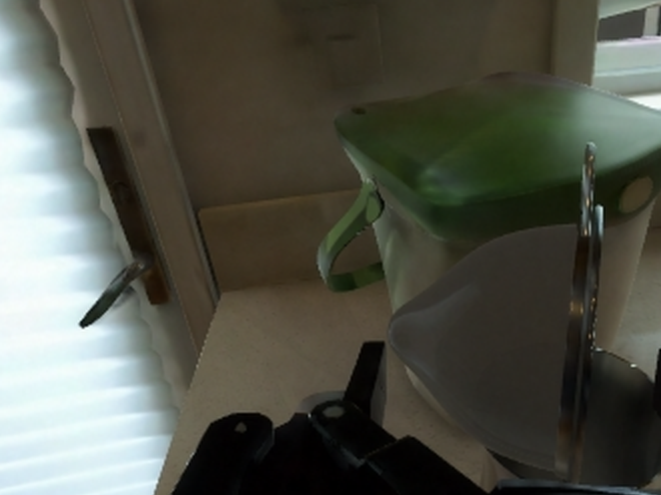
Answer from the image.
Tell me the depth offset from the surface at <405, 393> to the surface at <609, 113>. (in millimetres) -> -86 millimetres.
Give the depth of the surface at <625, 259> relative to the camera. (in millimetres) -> 331 millimetres.
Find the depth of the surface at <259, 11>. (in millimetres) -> 529 millimetres.
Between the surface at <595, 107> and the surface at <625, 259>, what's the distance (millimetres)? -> 123 millimetres.
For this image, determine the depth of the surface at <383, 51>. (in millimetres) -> 544 millimetres.
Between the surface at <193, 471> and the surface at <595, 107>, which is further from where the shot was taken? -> The surface at <595, 107>.
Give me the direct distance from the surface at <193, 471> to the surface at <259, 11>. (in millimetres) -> 521 millimetres.
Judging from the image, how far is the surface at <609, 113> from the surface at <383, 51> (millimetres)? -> 279 millimetres.
